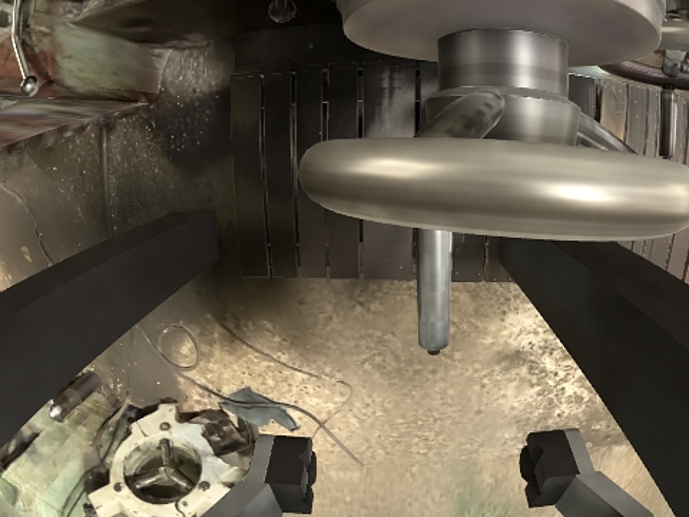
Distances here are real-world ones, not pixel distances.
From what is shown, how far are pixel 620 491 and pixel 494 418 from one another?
1238mm

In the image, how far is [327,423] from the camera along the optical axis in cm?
121.8

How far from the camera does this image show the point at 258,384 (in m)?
1.204

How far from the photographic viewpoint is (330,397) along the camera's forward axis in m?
1.184

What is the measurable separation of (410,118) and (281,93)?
1.043 feet

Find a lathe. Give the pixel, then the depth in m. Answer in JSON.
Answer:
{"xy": [463, 158], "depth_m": 0.062}

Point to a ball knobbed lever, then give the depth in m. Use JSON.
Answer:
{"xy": [33, 86], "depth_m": 0.418}

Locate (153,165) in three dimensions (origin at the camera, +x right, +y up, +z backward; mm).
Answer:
(-552, 270, -1036)

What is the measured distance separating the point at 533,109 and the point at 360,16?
5.0 cm

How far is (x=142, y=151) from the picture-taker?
40.45 inches

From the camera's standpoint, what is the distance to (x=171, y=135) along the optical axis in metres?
1.005

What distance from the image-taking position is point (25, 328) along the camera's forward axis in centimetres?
41.9

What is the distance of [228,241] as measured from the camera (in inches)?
42.25

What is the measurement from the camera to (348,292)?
1.073m

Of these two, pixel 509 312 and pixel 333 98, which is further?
pixel 509 312

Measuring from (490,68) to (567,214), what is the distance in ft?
0.173

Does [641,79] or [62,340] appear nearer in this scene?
[641,79]

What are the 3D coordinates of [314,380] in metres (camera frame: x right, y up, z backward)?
(-0.096, -0.370, -1.172)

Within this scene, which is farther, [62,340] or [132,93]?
[132,93]
